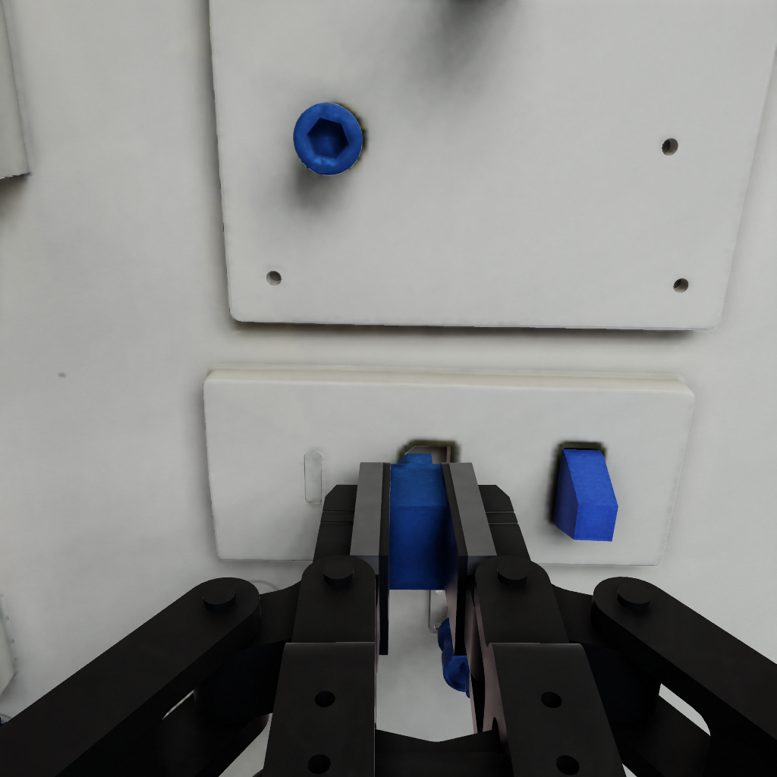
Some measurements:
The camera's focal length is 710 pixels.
1. Give me the width of the small blue fastener near [326, 146], please.
1.3 centimetres
2. Estimate the camera's range to the small blue block near [598, 506].
15.8 centimetres
3. How far into the scene is the small blue fastener near [326, 146], counting from the camera?
13.3 centimetres
